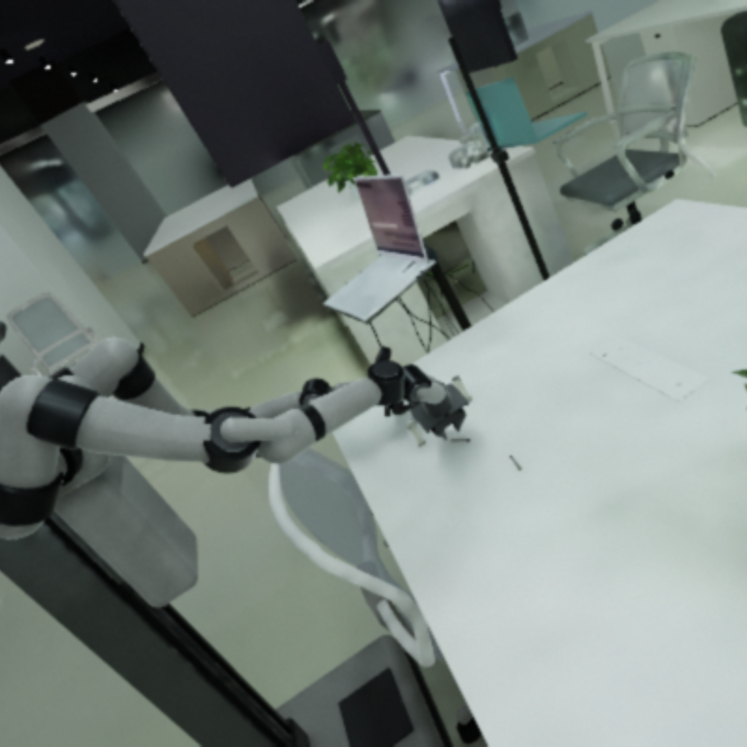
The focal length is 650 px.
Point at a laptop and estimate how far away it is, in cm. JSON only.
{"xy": [394, 282], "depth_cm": 178.8}
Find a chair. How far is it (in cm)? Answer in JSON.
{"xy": [628, 167], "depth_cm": 285.1}
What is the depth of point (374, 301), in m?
1.760
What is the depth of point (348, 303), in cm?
185.7
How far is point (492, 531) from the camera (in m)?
1.090
